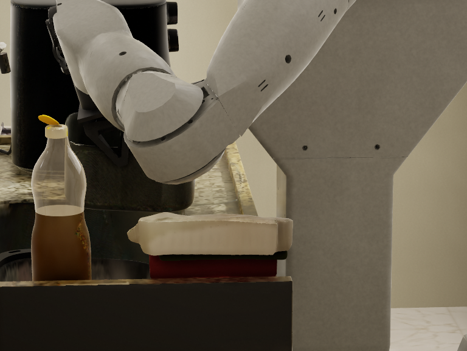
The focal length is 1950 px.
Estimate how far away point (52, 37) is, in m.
2.741
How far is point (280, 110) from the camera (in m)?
2.787
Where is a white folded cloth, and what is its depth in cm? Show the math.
Position in the image: (255, 228)
Endpoints: (127, 234), (292, 232)
Size in the image = sqrt((292 - 127)^2 + (234 - 232)^2) = 165 px
Physical size ≈ 19.9 cm
Depth = focal length * physical size / size in the image = 1950 * 19.9 / 165 = 235.2 cm
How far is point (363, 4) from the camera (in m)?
2.765
